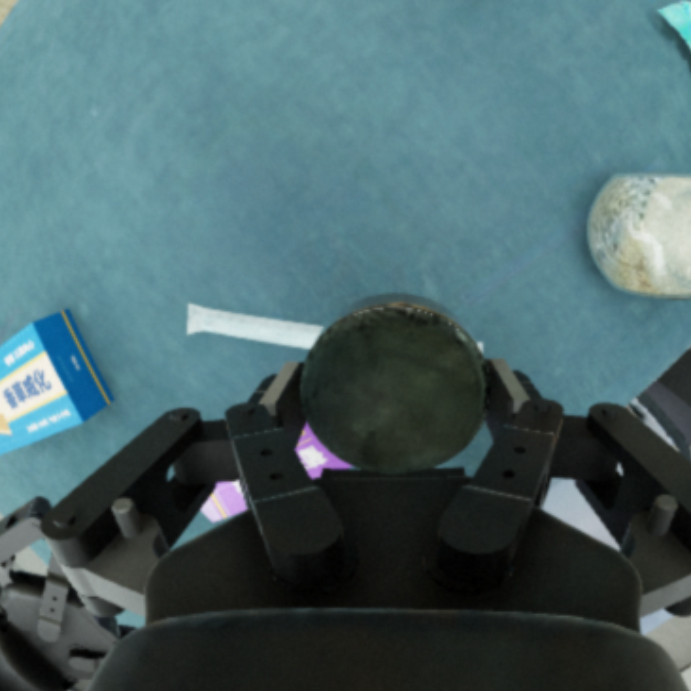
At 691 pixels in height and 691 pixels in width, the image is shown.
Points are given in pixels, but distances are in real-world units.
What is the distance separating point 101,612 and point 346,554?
58 millimetres

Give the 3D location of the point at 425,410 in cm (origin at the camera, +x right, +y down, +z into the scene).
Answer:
(2.7, 2.2, 14.0)

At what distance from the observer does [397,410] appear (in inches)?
5.57

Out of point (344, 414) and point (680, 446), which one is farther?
point (680, 446)

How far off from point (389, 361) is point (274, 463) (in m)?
0.063

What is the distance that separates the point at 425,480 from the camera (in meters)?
0.084

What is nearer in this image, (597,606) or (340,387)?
(597,606)

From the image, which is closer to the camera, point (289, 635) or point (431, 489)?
point (289, 635)

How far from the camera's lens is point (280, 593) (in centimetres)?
5.8

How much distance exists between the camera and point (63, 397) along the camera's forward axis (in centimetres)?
31.1

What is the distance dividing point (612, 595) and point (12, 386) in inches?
17.79

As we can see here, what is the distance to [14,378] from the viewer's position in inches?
12.48

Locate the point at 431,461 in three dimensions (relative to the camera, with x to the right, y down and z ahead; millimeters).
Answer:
(30, 42, 147)

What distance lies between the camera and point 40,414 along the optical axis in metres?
0.324

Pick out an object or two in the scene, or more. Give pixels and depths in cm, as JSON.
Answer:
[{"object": "long thin white packet", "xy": [304, 333], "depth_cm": 30.0}]

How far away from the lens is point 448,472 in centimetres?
8.7

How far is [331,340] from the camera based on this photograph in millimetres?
136

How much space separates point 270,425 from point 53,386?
1.016 feet
